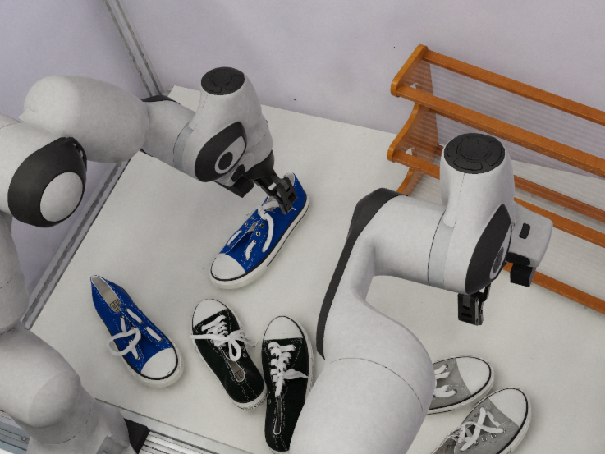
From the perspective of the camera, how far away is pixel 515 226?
1.224 meters

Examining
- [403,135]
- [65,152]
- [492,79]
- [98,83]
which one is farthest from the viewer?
[403,135]

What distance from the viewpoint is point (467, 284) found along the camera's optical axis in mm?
1111

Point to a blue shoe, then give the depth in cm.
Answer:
(267,238), 185.0 cm

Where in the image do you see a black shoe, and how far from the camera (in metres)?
(208, 328), 1.771 metres

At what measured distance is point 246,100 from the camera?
1580 mm

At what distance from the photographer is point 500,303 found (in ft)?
5.714

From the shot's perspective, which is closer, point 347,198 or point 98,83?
point 98,83

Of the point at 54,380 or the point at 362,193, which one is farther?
the point at 362,193

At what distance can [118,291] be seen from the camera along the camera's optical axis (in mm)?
1836

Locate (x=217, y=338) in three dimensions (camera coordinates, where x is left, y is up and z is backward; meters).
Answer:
(0.146, -0.191, -1.697)

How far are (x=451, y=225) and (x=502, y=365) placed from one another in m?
0.641

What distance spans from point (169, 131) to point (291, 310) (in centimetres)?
42.6

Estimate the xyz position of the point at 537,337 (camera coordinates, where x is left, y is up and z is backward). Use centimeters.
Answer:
(-40.4, -18.9, -169.4)

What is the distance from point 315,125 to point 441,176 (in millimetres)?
910

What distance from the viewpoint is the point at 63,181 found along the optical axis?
47.96 inches

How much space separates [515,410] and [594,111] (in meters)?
0.494

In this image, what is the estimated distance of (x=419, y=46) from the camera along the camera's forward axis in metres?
1.687

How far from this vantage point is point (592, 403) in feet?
5.286
